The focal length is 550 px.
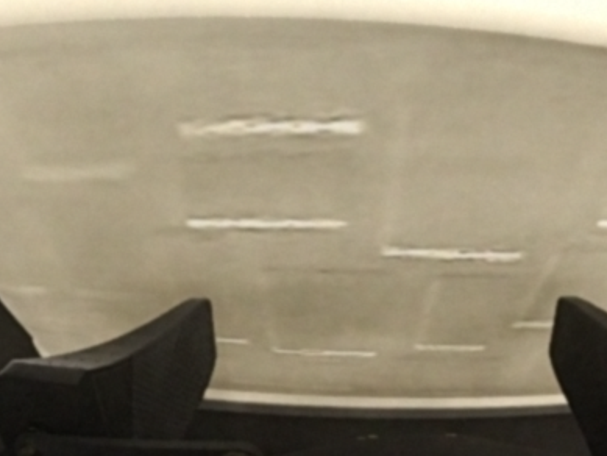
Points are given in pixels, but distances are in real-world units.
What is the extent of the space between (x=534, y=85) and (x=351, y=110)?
0.036 metres

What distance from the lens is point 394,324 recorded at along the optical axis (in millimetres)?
176

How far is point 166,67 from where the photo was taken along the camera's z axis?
0.332ft

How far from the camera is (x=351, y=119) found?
0.110 m

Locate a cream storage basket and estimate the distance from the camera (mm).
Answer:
(247, 19), 91 mm

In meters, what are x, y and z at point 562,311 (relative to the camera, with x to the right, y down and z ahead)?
(0.072, 0.024, 0.143)

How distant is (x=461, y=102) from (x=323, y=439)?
0.188m

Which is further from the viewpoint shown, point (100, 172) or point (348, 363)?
point (348, 363)

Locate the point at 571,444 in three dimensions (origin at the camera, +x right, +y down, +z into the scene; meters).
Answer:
(0.127, 0.106, 0.232)

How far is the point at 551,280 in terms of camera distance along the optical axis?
151 mm

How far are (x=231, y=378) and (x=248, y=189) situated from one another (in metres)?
0.118

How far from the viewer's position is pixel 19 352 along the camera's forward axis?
0.900 feet

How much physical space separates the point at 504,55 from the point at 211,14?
5.3cm

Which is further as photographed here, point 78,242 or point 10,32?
point 78,242

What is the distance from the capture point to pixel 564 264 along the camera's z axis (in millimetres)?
145

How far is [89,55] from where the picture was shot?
99mm

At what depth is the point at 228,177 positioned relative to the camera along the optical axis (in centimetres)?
12.6

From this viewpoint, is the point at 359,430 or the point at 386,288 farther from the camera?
the point at 359,430
